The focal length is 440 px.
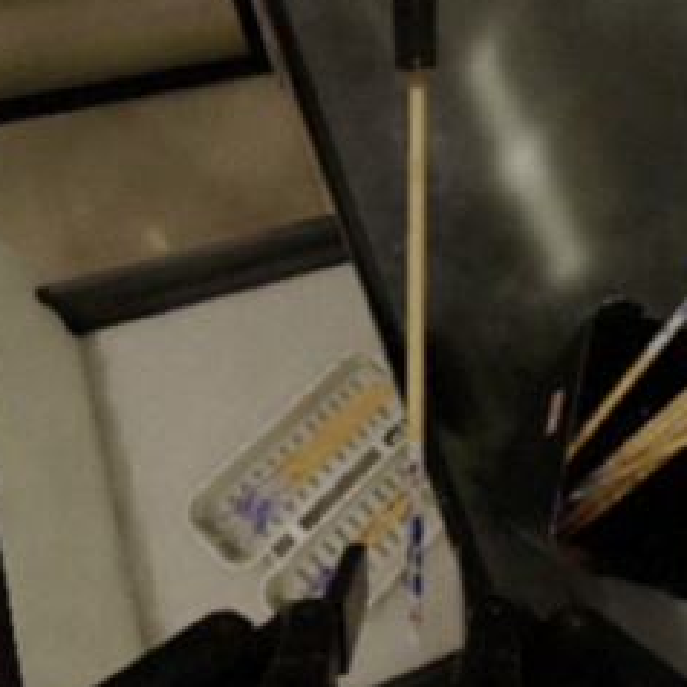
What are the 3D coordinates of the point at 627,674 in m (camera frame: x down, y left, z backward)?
(0.065, -0.056, -0.066)

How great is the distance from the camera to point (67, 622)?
1.370 ft

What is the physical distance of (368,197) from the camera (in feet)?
1.331

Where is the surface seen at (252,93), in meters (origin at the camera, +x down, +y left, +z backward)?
(-0.740, 0.204, -1.576)

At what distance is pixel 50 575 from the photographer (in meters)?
0.424

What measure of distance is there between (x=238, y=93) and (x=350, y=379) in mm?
1334

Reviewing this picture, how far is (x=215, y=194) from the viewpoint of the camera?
1465 millimetres

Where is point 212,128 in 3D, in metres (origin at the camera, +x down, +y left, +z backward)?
(-0.613, 0.317, -1.547)

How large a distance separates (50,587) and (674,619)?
1.666 feet

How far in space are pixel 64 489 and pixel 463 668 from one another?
504 mm

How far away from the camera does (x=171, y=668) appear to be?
91mm

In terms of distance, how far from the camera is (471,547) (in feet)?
0.431

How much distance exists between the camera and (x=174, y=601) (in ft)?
1.617

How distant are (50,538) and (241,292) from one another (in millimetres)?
317

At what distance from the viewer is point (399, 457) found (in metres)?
0.500

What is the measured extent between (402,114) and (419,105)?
293 millimetres

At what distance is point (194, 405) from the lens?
56.6 centimetres
